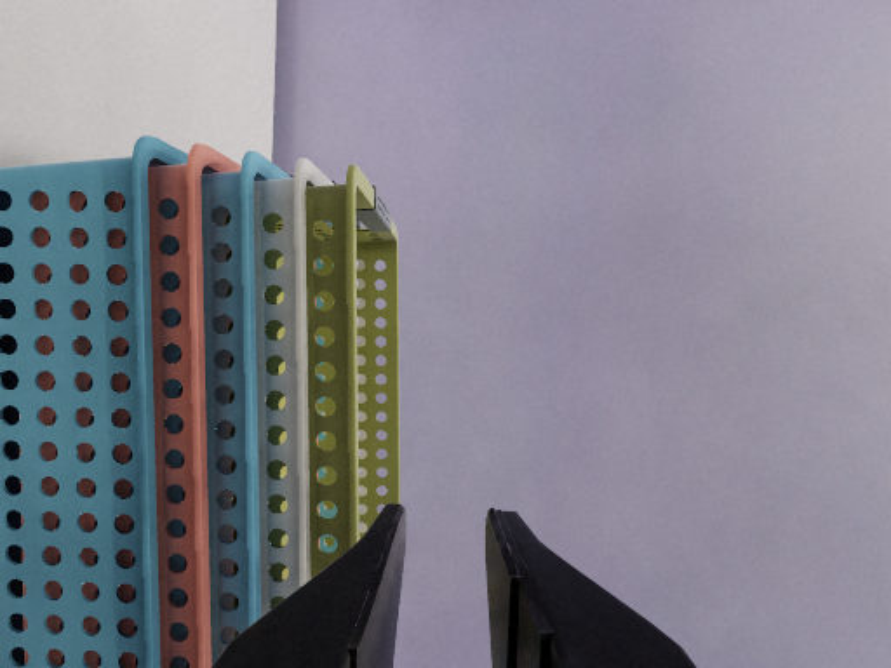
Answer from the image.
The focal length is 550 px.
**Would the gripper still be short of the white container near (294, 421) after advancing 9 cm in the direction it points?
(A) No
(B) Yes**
A

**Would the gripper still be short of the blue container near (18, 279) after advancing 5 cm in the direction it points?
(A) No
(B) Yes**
B

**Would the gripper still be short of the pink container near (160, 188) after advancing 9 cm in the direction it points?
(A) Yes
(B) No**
B

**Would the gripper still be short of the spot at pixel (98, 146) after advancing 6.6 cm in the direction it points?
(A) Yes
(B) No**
A

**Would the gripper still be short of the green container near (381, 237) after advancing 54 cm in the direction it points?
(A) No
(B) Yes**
A

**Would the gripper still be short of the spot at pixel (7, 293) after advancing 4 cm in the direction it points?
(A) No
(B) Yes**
B

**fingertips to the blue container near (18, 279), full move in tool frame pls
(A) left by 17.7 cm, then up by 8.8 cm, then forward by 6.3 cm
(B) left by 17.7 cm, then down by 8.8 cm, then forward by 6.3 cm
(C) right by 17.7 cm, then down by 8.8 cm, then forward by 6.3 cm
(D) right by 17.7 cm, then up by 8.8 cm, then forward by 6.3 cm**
A

